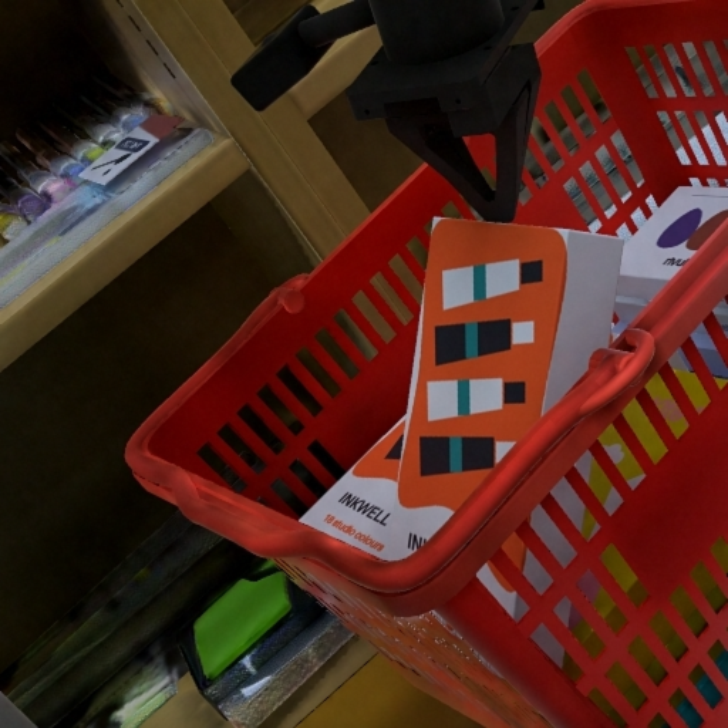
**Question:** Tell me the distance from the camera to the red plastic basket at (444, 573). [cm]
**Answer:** 62.9 cm

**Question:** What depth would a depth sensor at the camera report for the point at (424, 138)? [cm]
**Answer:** 71.6 cm

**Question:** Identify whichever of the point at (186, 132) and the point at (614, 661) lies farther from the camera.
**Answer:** the point at (186, 132)

